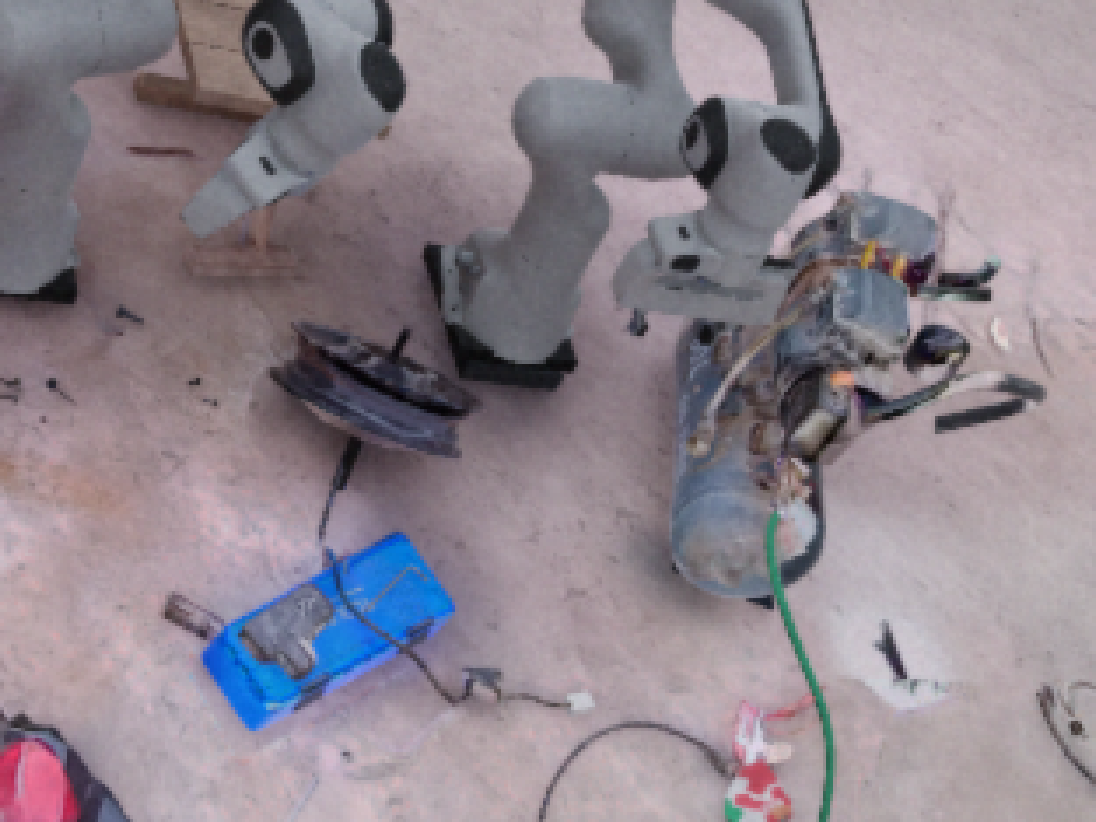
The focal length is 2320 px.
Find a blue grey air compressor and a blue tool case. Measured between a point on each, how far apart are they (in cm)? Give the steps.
Blue grey air compressor: at (852, 327), depth ≈ 271.5 cm
Blue tool case: at (239, 669), depth ≈ 250.9 cm
Gap in the image plane ≈ 80.4 cm
Depth gap = 271.5 − 250.9 = 20.6 cm
Straight-line distance = √(gap in the image plane² + depth gap²) = √(80.4² + 20.6²) = 83.0 cm
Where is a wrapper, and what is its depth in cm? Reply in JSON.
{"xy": [754, 788], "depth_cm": 277.5}
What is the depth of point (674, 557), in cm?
286.5
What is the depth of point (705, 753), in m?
2.79
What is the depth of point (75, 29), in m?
2.50
